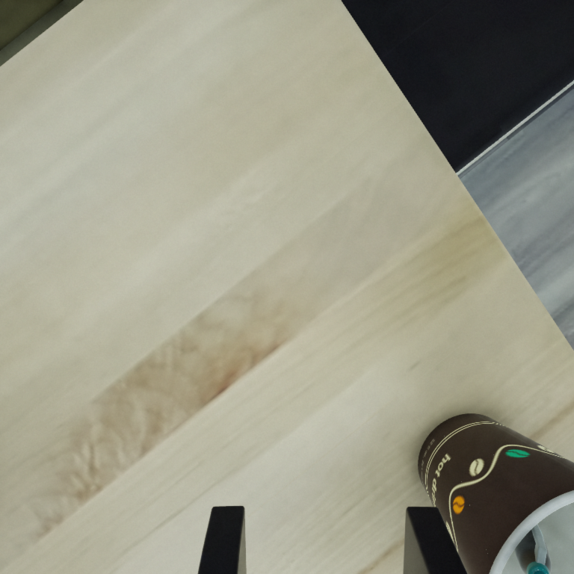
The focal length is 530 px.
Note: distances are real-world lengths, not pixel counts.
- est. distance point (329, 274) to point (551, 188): 113.5cm.
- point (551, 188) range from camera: 122.7cm.
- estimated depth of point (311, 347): 29.1cm.
